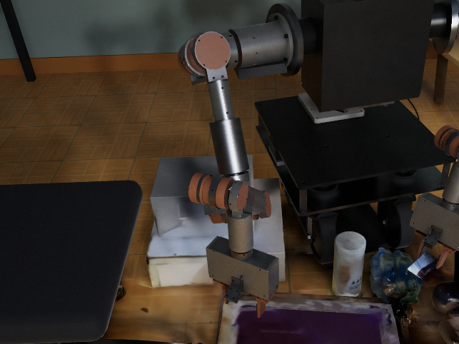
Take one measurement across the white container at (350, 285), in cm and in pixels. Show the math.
True size ≈ 8.5 cm
Edge pixels: (333, 271), (362, 274)
Size in the image = √((362 − 333)² + (274 − 271)²) = 29 px
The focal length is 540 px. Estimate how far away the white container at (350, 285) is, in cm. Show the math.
Depth = focal length × true size ÷ size in the image = 540 × 8.5 ÷ 29 = 158.3 cm
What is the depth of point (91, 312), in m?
0.962
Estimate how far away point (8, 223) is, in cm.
116.3
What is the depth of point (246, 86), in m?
2.801
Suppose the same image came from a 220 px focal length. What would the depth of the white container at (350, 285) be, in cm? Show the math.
Depth = focal length × true size ÷ size in the image = 220 × 8.5 ÷ 29 = 64.5 cm
